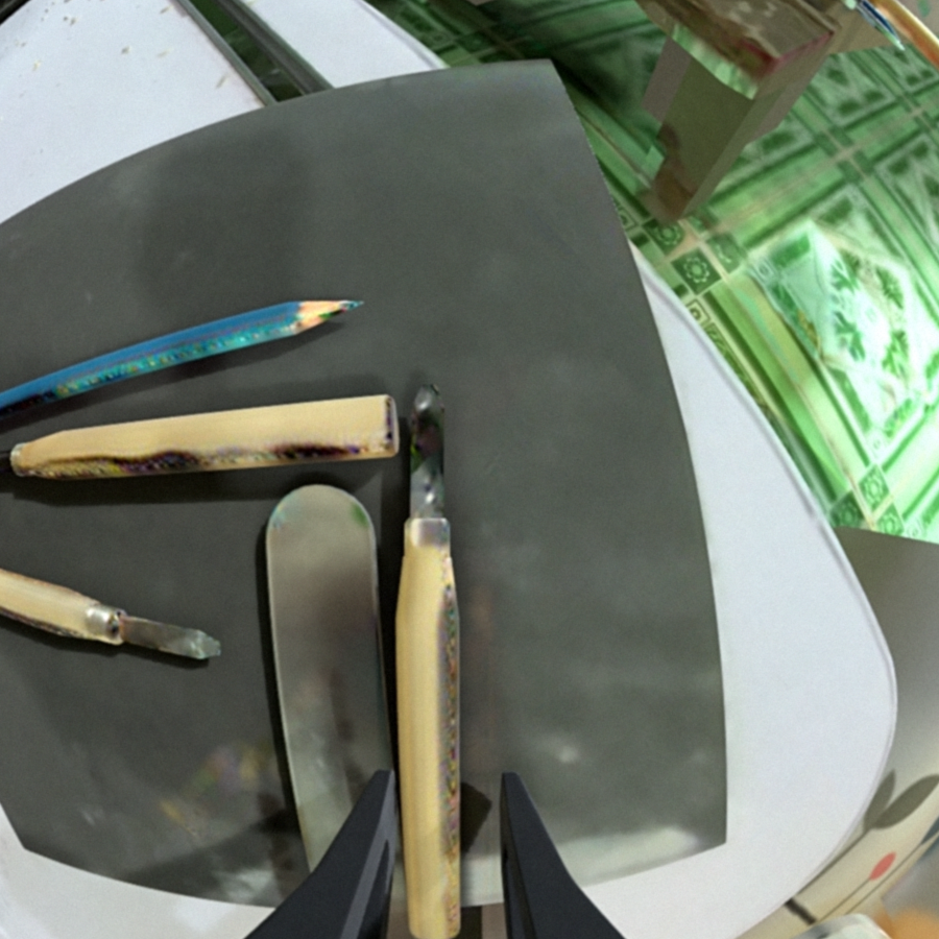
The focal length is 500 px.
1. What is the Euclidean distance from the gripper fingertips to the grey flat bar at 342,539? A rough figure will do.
About 0.06 m
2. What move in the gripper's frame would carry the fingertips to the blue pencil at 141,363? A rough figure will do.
0.08 m to the left, 0.08 m up, 0.04 m forward
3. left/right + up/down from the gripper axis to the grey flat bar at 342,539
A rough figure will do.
0.02 m to the left, 0.05 m up
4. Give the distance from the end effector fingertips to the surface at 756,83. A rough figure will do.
About 0.26 m
